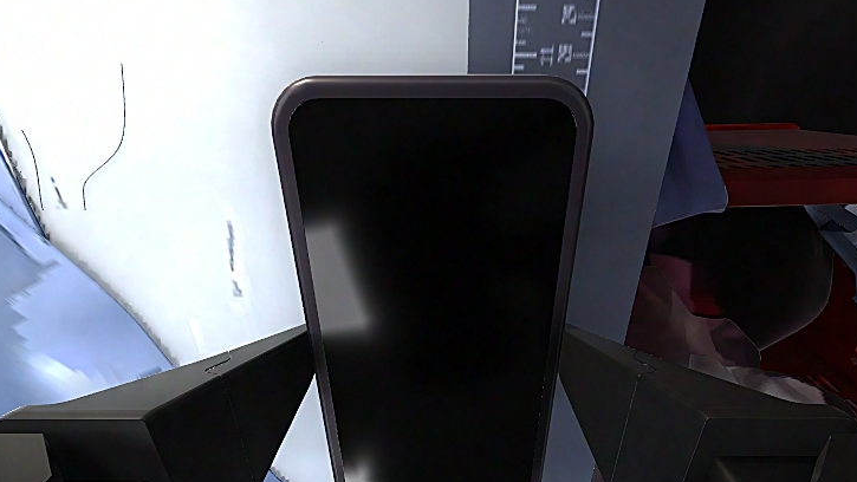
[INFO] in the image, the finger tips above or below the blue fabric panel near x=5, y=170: below
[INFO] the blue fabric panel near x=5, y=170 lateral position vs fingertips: left 0.14 meters
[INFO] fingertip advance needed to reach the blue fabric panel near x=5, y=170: 0.02 meters
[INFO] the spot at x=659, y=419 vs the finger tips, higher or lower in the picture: lower
